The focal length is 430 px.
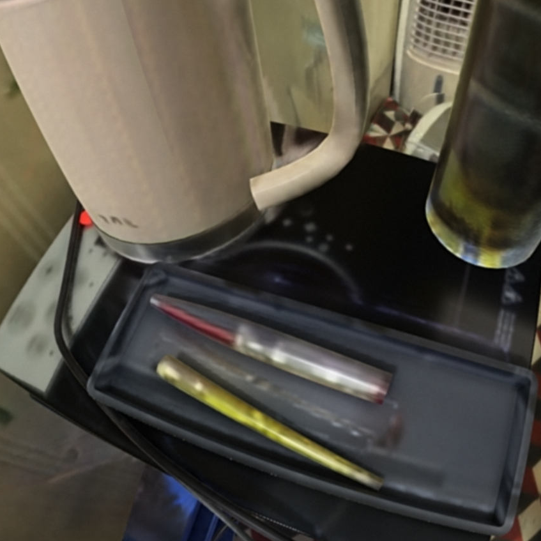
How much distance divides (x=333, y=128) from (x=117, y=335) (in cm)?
17.3

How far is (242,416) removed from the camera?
0.213 m

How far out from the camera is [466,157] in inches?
6.57

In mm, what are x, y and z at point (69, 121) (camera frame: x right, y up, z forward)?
(-108, 80, 201)

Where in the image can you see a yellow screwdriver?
(200, 388)

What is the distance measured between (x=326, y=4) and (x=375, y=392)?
0.186 metres

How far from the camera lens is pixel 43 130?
0.731 feet

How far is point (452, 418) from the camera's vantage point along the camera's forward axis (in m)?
0.208

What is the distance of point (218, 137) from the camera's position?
9.36 inches

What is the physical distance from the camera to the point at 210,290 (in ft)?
0.861

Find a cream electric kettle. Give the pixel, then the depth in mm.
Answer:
(142, 71), 183 mm

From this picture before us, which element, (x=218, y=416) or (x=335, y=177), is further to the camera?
(x=335, y=177)

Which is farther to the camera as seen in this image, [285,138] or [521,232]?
[285,138]

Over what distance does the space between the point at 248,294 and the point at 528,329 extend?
189 mm

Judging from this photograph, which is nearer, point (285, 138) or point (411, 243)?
point (411, 243)

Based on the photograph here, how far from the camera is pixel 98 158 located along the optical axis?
0.221m

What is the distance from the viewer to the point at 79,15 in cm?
15.1

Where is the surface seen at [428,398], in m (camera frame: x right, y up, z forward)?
(0.087, -0.071, 0.216)

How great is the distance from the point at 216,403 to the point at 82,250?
0.189 meters
